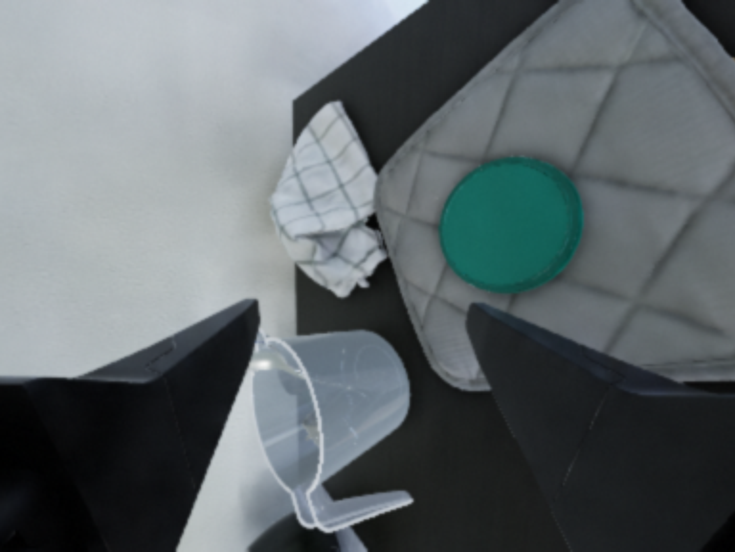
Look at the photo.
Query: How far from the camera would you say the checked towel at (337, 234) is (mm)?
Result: about 316 mm
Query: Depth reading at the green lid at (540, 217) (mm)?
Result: about 194 mm
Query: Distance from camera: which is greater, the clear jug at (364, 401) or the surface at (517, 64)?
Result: the clear jug at (364, 401)
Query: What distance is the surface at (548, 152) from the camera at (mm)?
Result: about 193 mm
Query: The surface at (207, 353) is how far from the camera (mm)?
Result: about 69 mm
